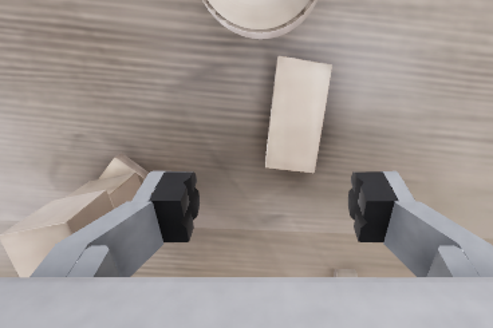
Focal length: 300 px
According to the wrist camera, the flat wooden block seen at (296, 97) sits relative to the claw's center line at 0.9 centimeters up.
For the fingers to line up with the flat wooden block seen at (296, 97), the hand should shift 1.2 centimeters right.
Measured against the claw, the flat square wooden block seen at (119, 169) lies left.
The remaining forward travel before the fingers are even with the flat wooden block seen at (296, 97) is 6.2 centimeters.
Measured along the approach axis, the fingertips are short of the flat square wooden block seen at (119, 169) by 5.8 centimeters.
